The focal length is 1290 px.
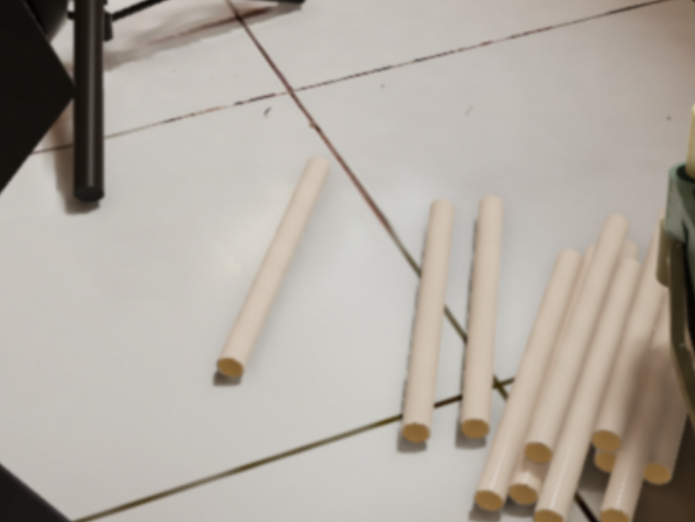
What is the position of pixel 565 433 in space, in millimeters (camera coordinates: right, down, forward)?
(128, 102, 753)

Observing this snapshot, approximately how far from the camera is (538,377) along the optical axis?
820 millimetres

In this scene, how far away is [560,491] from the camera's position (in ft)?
2.35

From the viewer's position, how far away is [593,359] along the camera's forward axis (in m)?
0.80

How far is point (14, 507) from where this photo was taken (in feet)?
1.45

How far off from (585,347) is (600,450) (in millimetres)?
79

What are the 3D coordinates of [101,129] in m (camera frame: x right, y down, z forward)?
(-0.192, -0.102, 1.044)

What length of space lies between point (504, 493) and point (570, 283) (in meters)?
0.20

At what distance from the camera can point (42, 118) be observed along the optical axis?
45.1cm

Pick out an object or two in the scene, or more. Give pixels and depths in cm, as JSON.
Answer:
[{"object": "beige tube", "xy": [590, 377], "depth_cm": 78.8}]

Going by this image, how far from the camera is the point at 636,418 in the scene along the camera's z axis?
76.6 cm

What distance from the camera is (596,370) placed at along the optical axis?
2.599ft

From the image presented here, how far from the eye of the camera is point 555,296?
87.8 cm
